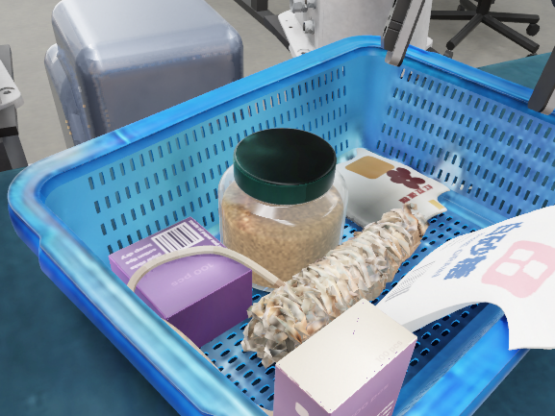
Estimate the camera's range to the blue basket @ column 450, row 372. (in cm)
22.7
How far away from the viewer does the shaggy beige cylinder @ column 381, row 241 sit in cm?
37.7
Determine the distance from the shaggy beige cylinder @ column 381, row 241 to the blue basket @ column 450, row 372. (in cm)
15.7
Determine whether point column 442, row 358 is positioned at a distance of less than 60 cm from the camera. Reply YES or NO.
YES
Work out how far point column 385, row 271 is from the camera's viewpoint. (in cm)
36.6
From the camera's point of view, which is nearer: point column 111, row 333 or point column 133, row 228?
point column 111, row 333
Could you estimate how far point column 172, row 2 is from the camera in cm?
76.5
